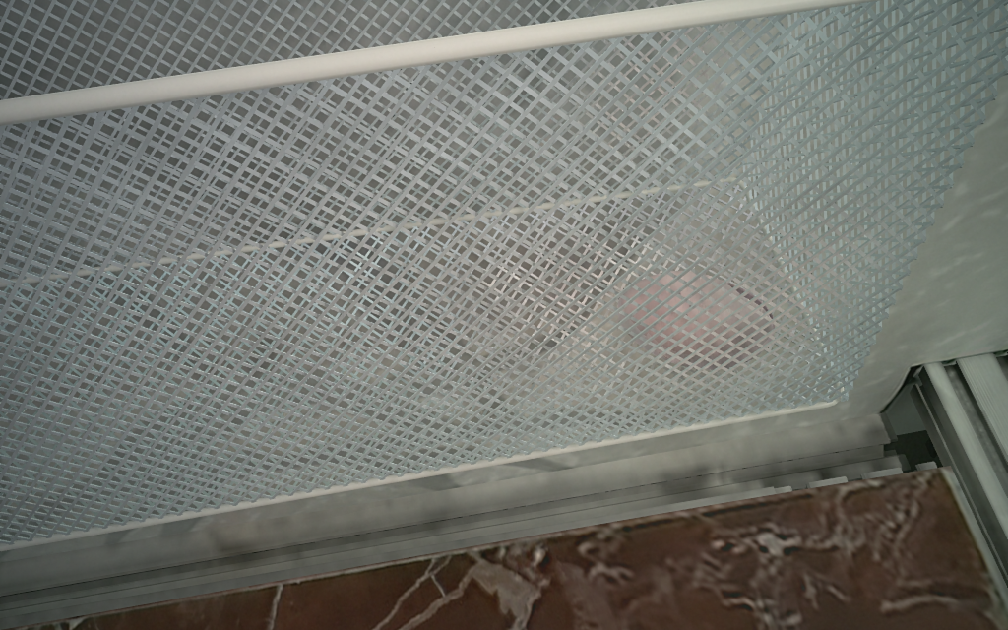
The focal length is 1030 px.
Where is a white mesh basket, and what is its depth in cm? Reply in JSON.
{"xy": [158, 95], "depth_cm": 17.3}
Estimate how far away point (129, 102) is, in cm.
17.3
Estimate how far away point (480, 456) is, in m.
0.32
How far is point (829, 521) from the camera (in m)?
0.51
